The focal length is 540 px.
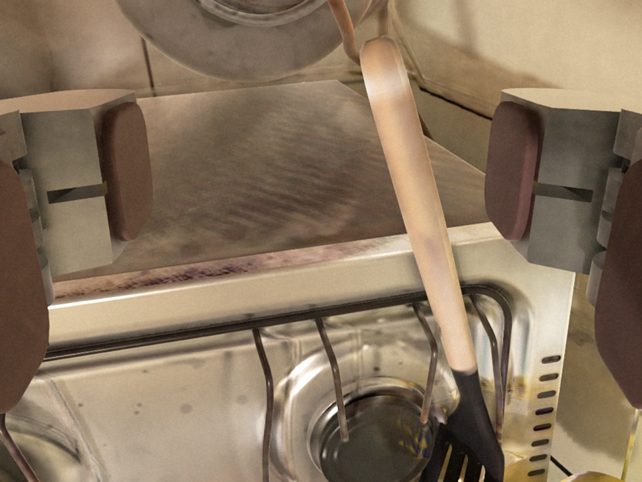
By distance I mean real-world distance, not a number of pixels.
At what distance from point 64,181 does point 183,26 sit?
0.547m

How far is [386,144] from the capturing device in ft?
0.816

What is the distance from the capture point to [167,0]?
58.1 cm

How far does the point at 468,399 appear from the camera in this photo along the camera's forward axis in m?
0.311

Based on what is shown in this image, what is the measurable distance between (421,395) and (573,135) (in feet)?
0.815

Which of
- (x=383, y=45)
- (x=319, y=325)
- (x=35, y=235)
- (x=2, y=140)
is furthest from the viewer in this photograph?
(x=319, y=325)

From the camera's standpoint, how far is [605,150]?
103 mm

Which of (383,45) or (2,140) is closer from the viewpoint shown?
(2,140)

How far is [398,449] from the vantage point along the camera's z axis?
32.0 centimetres

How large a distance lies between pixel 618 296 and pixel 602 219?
2.9cm

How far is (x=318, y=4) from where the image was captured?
552 millimetres

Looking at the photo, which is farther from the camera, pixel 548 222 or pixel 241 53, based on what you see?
pixel 241 53

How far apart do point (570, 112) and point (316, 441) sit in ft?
0.877

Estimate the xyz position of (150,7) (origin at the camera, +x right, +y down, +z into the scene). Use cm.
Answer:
(-18.5, -25.2, 58.8)

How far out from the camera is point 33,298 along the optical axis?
76mm

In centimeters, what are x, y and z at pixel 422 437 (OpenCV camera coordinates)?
(6.0, 11.6, 32.1)

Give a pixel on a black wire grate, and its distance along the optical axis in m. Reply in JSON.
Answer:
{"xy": [325, 341], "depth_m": 0.280}

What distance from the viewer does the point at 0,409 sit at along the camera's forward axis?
0.065m

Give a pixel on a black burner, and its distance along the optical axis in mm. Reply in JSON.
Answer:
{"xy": [389, 426], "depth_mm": 312}
